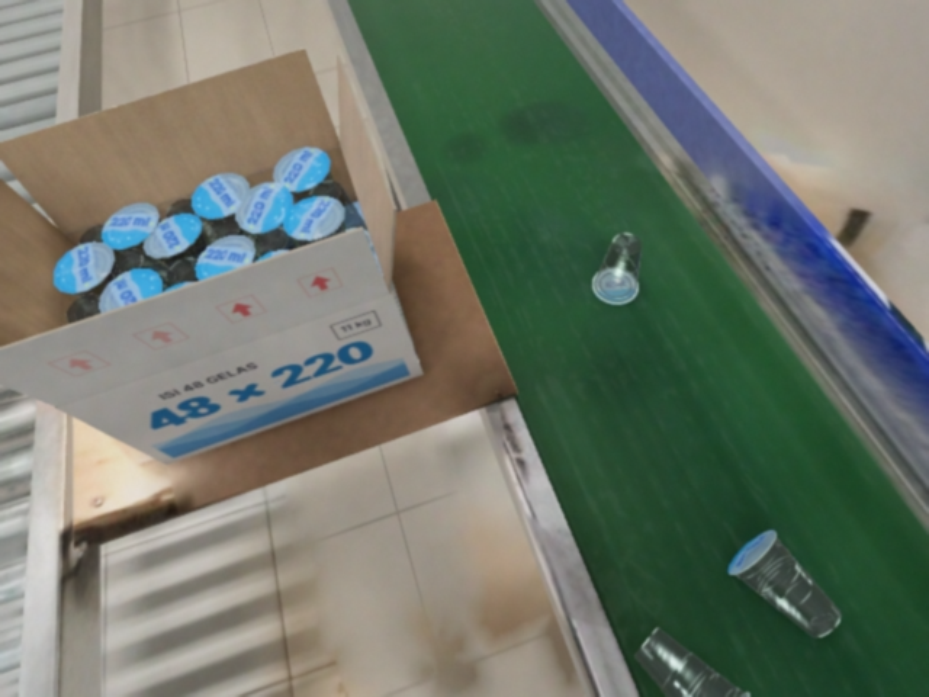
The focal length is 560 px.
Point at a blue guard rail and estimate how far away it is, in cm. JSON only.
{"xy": [845, 312], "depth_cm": 64.0}
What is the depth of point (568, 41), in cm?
102.9
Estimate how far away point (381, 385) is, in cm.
65.0
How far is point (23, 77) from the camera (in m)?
1.102
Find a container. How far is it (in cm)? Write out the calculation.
Position in the image: (192, 195)
Endpoints: (137, 98), (242, 438)
Size in pixels = √((242 - 137)² + (438 - 98)²) = 356 px
Physical size ≈ 35.9 cm
Distance = focal length · physical size / size in pixels = 560 · 35.9 / 356 = 56.5 cm
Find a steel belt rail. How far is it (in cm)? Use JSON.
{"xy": [556, 569], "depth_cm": 55.9}
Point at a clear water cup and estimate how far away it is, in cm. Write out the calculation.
Position in the image: (623, 273)
Endpoints: (606, 302), (639, 238)
Size in pixels = √((639 - 606)² + (302 - 238)²) = 72 px
Physical size ≈ 9.9 cm
Distance = focal length · physical size / size in pixels = 560 · 9.9 / 72 = 77.0 cm
